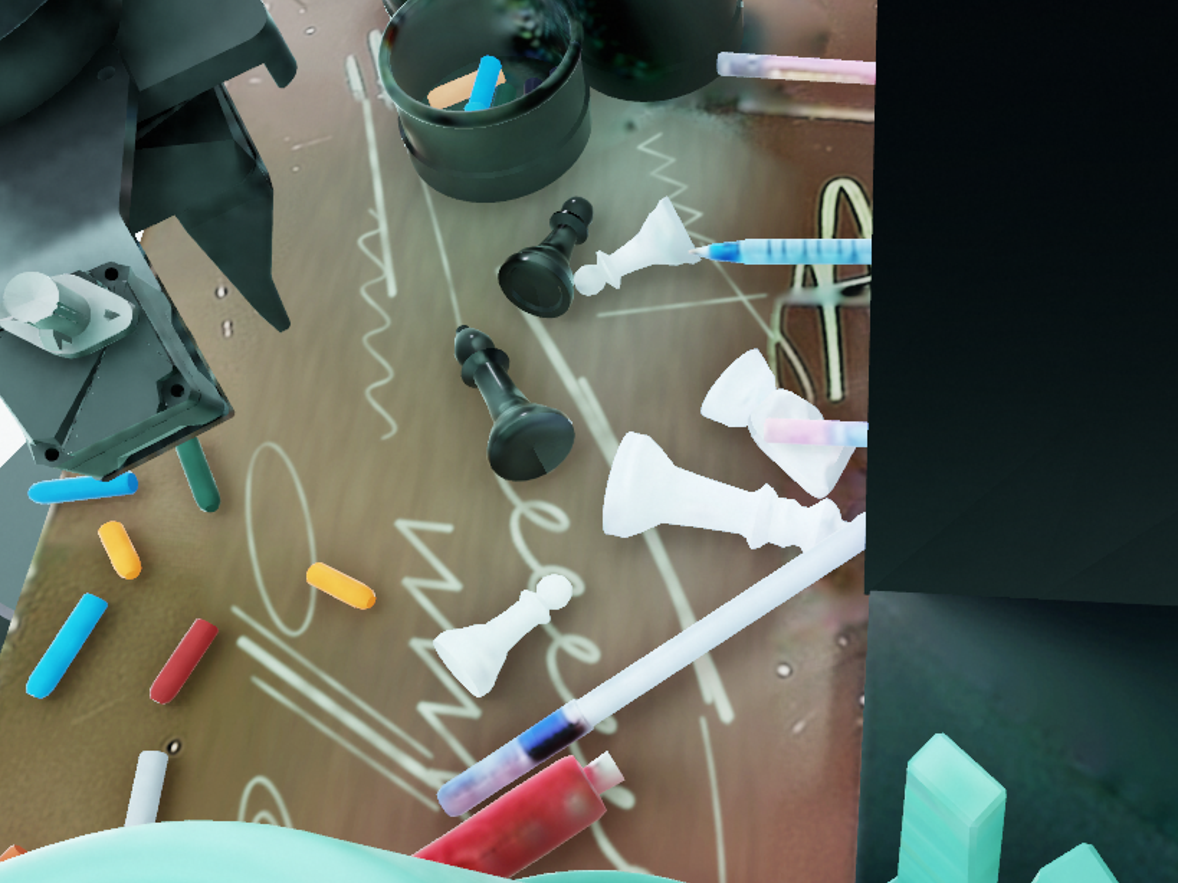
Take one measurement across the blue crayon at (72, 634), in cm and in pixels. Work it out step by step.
True span ≈ 3.0 cm
Endpoints: (33, 695), (97, 597)
Span in pixels = sqrt((97 - 33)^2 + (695 - 597)^2) = 117 px
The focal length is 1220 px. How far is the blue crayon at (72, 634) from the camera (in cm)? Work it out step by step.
Distance = focal length * true span / span in pixels = 1220 * 3.0 / 117 = 31.3 cm
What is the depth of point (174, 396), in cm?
19.2
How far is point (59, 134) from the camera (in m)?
0.22
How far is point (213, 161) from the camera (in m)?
0.24
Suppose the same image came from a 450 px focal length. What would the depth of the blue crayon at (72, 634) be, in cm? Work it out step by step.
Distance = focal length * true span / span in pixels = 450 * 3.0 / 117 = 11.5 cm
